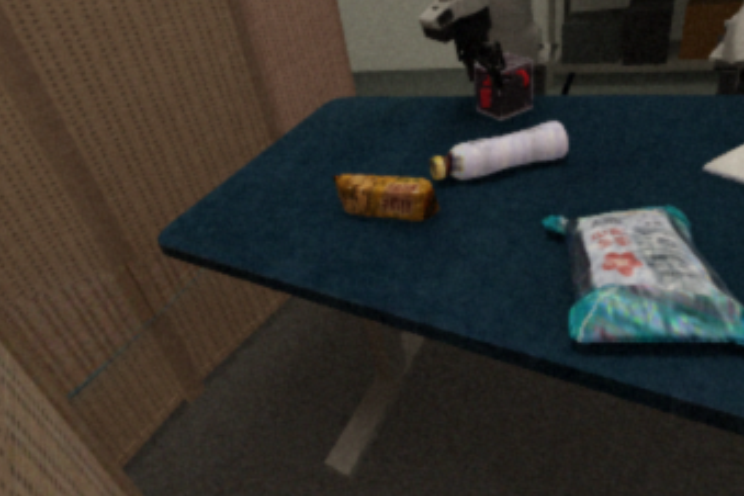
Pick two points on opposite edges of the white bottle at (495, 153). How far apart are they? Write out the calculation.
Actual size ~ 20.0 cm
Edges: (445, 166), (566, 137)
Size in pixels = sqrt((566 - 445)**2 + (166 - 137)**2) = 124 px
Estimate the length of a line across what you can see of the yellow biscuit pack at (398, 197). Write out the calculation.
Actual size ~ 16.1 cm
Edges: (338, 192), (436, 201)
Size in pixels = sqrt((436 - 338)**2 + (201 - 192)**2) = 98 px
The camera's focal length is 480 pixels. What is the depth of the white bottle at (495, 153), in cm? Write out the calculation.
Depth = focal length * actual size / size in pixels = 480 * 20.0 / 124 = 77.4 cm
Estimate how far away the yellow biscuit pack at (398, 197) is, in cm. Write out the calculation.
Depth = focal length * actual size / size in pixels = 480 * 16.1 / 98 = 78.9 cm
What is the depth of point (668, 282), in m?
0.510
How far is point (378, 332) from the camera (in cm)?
123.1
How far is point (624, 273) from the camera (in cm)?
53.2
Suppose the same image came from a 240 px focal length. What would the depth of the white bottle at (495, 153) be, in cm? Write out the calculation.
Depth = focal length * actual size / size in pixels = 240 * 20.0 / 124 = 38.7 cm
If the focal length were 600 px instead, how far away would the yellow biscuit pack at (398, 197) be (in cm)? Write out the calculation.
Depth = focal length * actual size / size in pixels = 600 * 16.1 / 98 = 98.6 cm
